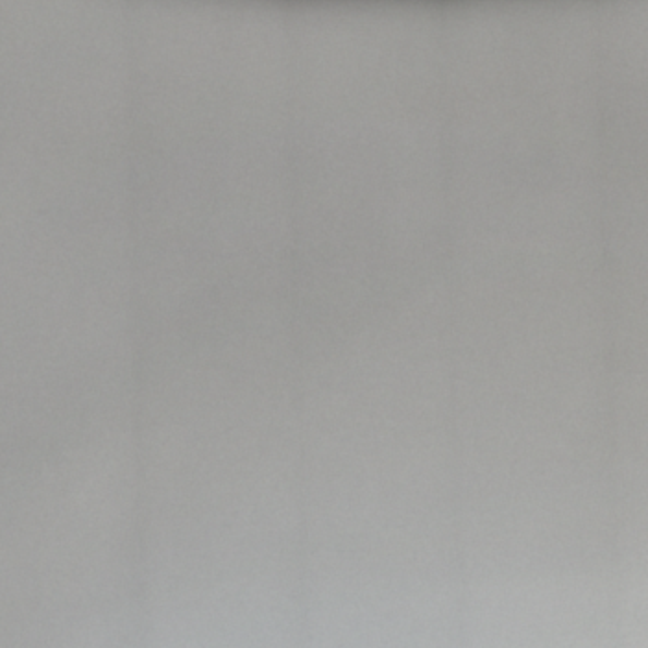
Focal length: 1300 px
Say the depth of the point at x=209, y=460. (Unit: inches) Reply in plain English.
The photo places the point at x=209, y=460 at a depth of 5.1 in.
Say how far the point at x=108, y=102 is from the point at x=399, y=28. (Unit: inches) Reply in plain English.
Measured point to point, the point at x=108, y=102 and the point at x=399, y=28 are 1.2 in apart.
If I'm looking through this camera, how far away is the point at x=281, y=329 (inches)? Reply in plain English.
The camera is separated from the point at x=281, y=329 by 5.3 in.
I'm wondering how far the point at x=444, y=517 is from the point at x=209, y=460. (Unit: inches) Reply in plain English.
The 3D distance between the point at x=209, y=460 and the point at x=444, y=517 comes to 1.0 in.
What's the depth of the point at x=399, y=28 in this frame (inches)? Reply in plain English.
From the lens, the point at x=399, y=28 is about 5.4 in away.
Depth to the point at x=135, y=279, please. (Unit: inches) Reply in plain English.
Seen from the camera, the point at x=135, y=279 lies at a depth of 5.1 in.
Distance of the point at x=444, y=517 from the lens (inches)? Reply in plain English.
The distance between the camera and the point at x=444, y=517 comes out to 5.3 in.
